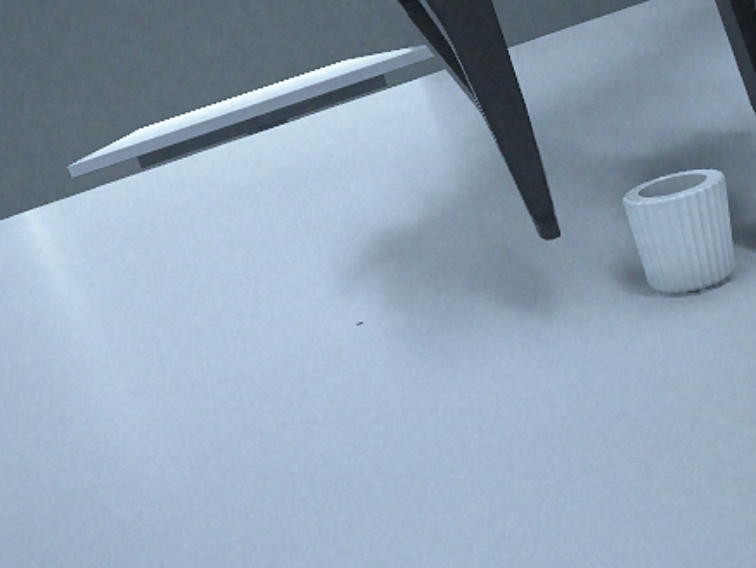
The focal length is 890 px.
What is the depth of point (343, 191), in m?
0.359
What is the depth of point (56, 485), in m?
0.152
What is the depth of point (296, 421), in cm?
14.5
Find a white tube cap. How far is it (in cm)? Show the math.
Location: (663, 212)
Opposite edges: (635, 241), (729, 222)
Size in pixels = √((729 - 635)² + (241 - 222)²) = 96 px
Real size ≈ 1.5 cm
Depth = focal length × real size / size in pixels = 890 × 1.5 / 96 = 13.9 cm
